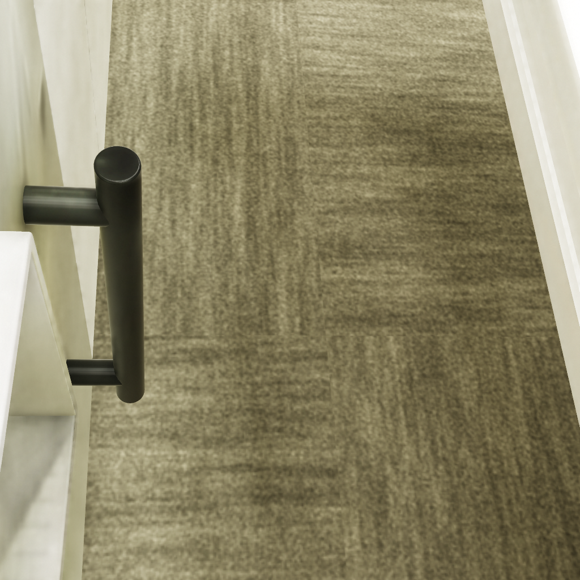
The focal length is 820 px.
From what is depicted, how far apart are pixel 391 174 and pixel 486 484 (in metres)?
0.303

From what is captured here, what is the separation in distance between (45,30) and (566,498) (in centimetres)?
53.1

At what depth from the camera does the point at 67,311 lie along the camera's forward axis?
16.81 inches

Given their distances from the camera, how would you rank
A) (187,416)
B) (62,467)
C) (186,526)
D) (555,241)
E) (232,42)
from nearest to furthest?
(555,241)
(62,467)
(186,526)
(187,416)
(232,42)

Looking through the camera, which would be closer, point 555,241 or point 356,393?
point 555,241

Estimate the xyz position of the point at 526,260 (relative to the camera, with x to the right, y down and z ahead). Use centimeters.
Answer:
(22.0, -2.7, 76.1)

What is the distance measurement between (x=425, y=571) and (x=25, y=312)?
0.461 m

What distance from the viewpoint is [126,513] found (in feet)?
1.974

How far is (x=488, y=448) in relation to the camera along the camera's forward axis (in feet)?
2.190

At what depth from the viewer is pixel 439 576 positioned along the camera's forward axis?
613mm

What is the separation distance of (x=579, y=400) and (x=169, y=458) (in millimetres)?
551

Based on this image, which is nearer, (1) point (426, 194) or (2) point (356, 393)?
(2) point (356, 393)

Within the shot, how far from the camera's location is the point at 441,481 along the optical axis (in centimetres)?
64.9

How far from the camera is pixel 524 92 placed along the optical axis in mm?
120

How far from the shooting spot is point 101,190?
274 millimetres

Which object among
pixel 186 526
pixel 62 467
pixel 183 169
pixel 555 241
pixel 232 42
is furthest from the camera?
pixel 232 42

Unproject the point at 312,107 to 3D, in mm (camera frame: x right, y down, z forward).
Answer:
(23, -181, 810)

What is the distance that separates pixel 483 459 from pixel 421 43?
1.482 ft

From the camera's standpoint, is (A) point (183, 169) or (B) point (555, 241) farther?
(A) point (183, 169)

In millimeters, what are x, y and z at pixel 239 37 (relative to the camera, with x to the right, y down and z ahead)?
(-51, -259, 840)

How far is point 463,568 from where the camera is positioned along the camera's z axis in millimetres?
619

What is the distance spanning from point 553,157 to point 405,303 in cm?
60.7

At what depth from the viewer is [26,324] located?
249 millimetres
